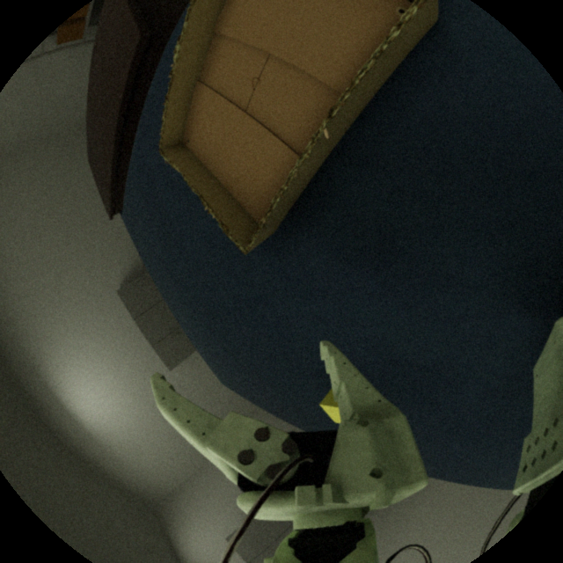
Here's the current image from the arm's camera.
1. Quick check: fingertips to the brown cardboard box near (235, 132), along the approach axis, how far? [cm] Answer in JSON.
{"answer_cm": 9.8}
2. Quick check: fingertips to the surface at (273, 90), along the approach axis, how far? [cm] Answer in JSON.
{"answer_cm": 6.6}
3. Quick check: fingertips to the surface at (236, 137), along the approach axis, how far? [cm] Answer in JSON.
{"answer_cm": 9.9}
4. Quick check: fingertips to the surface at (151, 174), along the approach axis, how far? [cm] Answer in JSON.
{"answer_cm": 27.3}
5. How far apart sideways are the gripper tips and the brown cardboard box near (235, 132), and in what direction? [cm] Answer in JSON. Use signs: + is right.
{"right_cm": -4.8}
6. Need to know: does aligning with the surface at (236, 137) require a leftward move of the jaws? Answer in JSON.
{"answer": true}
